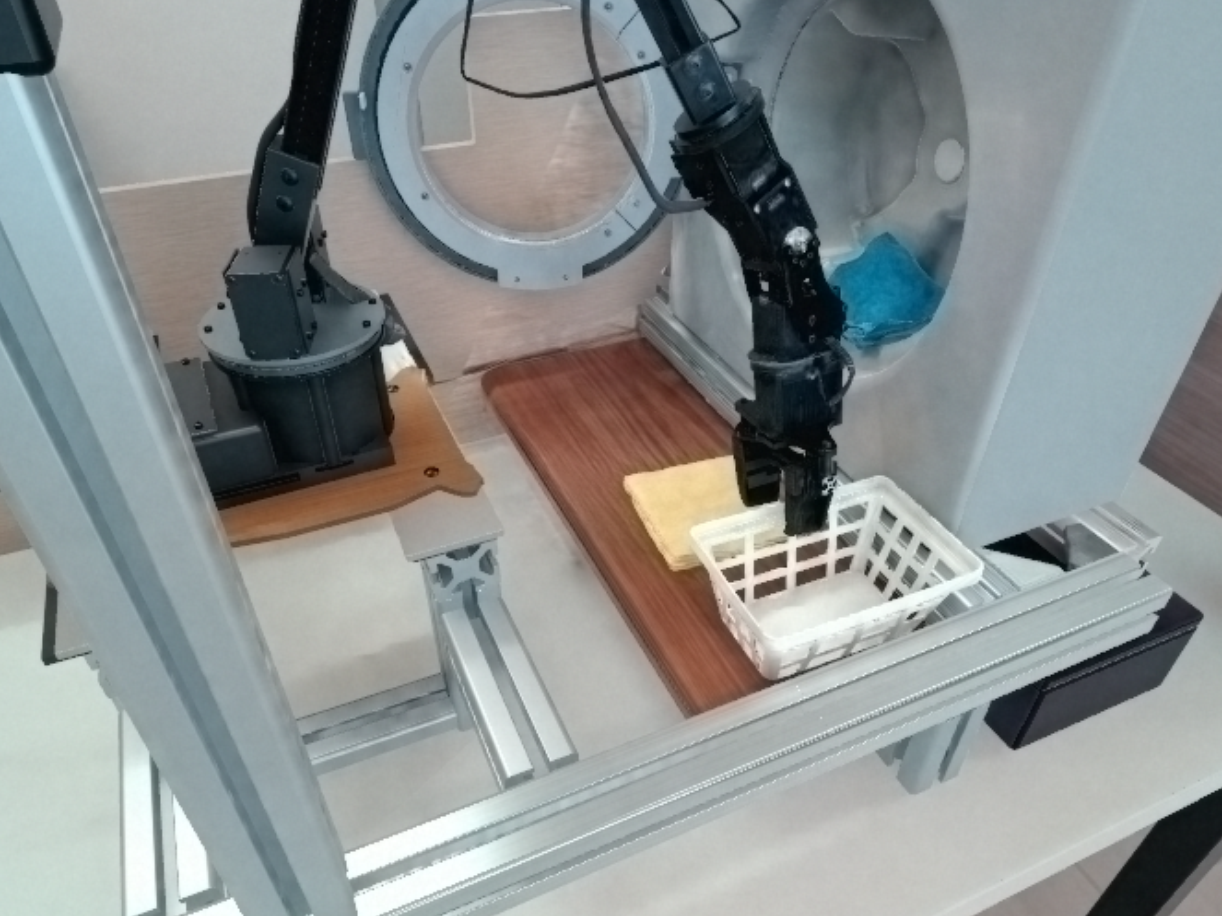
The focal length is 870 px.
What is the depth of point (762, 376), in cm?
51.1
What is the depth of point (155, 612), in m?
0.255
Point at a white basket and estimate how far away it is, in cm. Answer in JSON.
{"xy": [841, 612], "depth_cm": 56.5}
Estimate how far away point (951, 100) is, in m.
0.583
